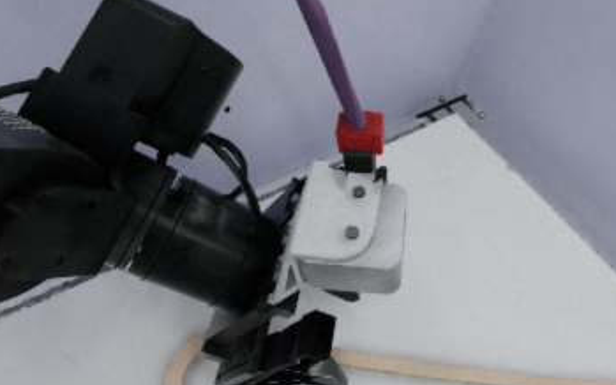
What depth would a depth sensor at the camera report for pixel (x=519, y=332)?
15 inches.
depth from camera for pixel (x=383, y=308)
15 inches.
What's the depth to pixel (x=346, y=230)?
7 inches.
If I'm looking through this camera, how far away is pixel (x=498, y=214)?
18 inches.
